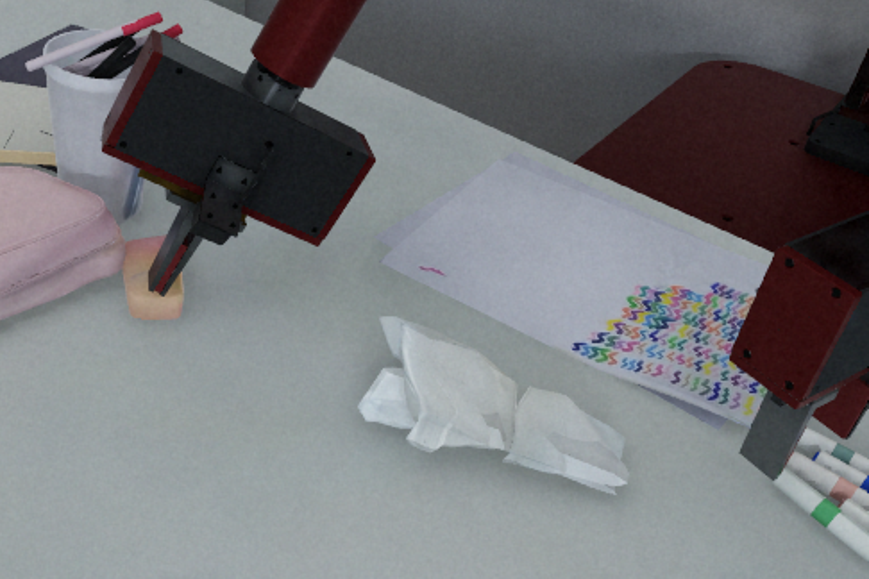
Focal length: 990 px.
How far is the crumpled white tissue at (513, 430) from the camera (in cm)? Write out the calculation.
Actual span ≈ 15.9 cm
Edges: (382, 368), (627, 484)
Apparent span = √((627 - 382)² + (484 - 368)²) = 271 px
Depth = focal length · actual span / apparent span = 990 · 15.9 / 271 = 58.1 cm
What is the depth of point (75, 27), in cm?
106.4
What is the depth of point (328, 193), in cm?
65.2
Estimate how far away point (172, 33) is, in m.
0.738
